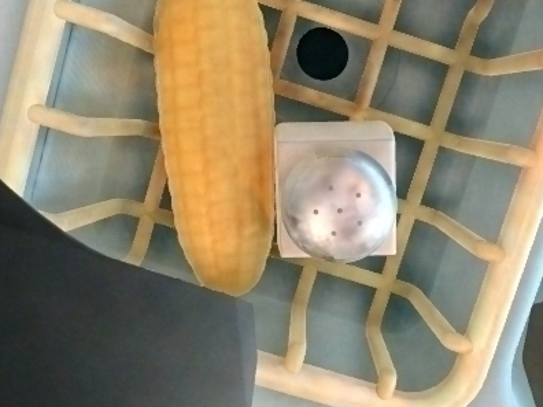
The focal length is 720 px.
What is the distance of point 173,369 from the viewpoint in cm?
6.3

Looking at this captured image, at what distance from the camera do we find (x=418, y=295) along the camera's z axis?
0.708 feet

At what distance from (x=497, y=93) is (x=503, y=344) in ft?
0.27

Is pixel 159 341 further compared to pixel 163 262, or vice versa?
pixel 163 262

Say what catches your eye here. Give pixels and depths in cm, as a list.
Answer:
- yellow dish rack [473,361]: 17.7 cm
- white shaker [355,198]: 14.9 cm
- yellow toy corn cob [226,33]: 19.3 cm

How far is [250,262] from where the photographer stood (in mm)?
203

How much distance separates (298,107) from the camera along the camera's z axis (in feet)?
0.77

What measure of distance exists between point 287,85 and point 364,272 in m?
0.06

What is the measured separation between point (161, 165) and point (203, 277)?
0.04 m

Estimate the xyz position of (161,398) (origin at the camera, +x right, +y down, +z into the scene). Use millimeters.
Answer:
(-9, 16, 59)

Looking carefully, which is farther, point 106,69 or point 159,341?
point 106,69

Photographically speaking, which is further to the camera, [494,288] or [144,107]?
[144,107]

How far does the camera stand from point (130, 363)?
52 mm

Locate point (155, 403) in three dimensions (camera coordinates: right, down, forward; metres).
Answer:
(-0.009, 0.016, 0.058)

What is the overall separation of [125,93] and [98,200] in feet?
0.12

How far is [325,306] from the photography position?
238 mm

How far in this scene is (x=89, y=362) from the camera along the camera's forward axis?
0.145ft

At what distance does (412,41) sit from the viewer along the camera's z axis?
0.22 meters
